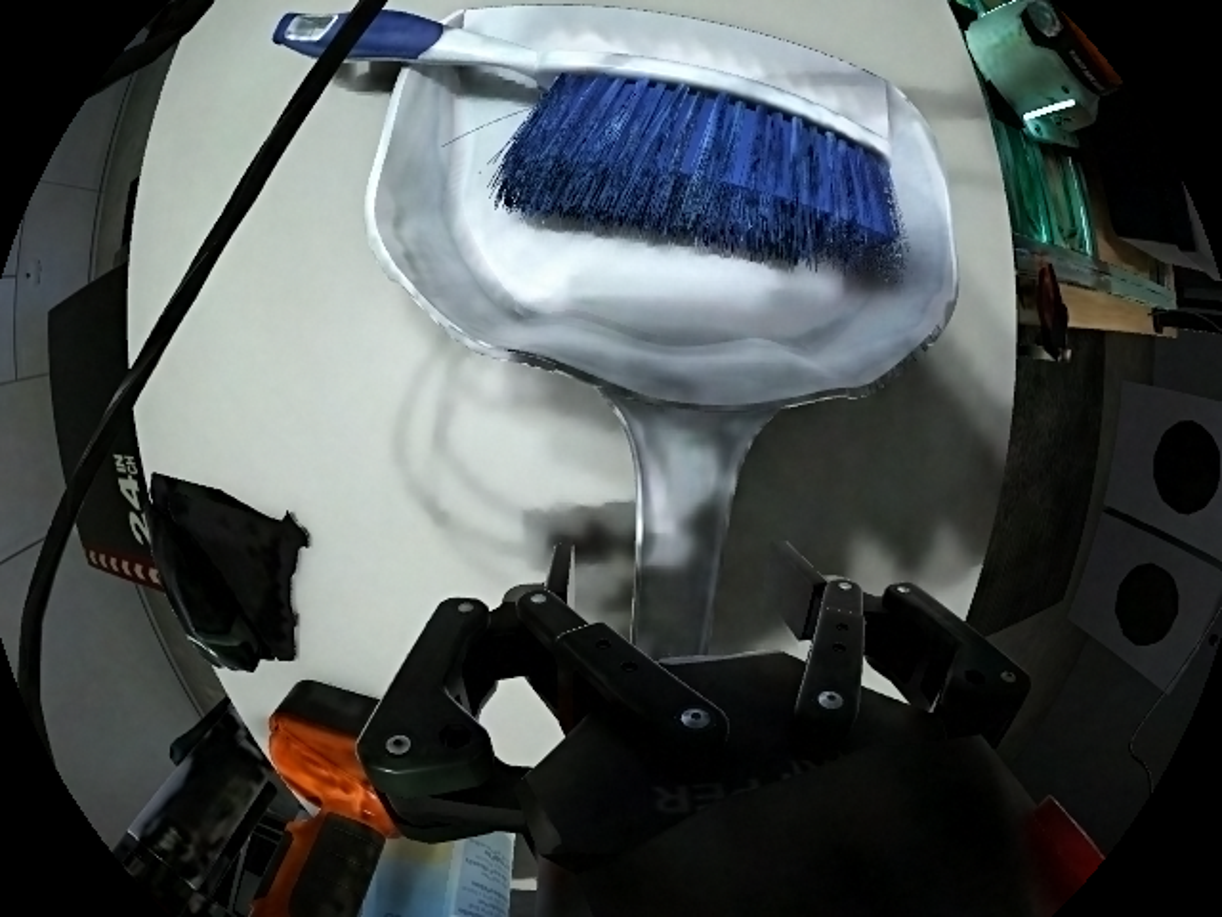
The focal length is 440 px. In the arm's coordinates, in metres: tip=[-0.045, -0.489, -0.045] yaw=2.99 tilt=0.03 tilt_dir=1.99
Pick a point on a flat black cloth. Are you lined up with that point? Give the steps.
Flat black cloth: at (222, 532)
Spot straight below the gripper: (655, 518)
Error right in the picture ≈ -0.258 m
Error up in the picture ≈ -0.018 m
Picture right, in the arm's axes = (cos(yaw), sin(yaw)) = (cos(2.99), sin(2.99)) = (-0.989, 0.151)
Picture up, in the arm's axes = (-sin(yaw), cos(yaw)) = (-0.151, -0.989)
Move = error right × picture right + error up × picture up = -0.258 × (-0.989, 0.151) + (-0.018) × (-0.151, -0.989) = (0.258, -0.021) m
Goal = tip + move = (-0.045, -0.489) + (0.258, -0.021) = (0.213, -0.510) m
Distance to move = √(0.258² + (-0.021)²) = 0.259 m
Lined up (within 0.02 m)? 0.259 ≥ 0.02, so no
